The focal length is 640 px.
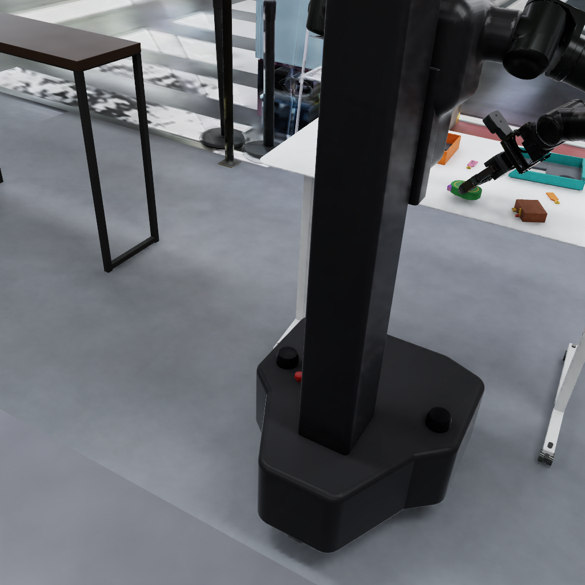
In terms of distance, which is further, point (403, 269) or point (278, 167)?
point (403, 269)

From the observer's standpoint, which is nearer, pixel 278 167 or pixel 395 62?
pixel 395 62

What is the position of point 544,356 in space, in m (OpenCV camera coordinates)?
(0.984, 0.251, 2.497)

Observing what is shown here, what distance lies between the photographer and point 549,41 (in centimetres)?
120.7

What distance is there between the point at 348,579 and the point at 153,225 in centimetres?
187.2

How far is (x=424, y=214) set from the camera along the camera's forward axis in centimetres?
342.6

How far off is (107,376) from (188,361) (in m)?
0.294

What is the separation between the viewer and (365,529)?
1697 millimetres

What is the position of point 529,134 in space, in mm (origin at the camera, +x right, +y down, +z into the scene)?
(585, -389, 1577)

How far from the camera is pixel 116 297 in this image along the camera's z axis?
2685 mm

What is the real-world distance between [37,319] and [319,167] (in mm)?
1720

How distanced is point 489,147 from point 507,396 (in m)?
0.883

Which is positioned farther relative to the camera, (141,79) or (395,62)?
(141,79)

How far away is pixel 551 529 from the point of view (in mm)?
1858

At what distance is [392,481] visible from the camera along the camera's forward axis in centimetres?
164.4

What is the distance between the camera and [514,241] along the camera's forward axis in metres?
3.227

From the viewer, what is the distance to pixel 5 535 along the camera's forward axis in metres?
1.761
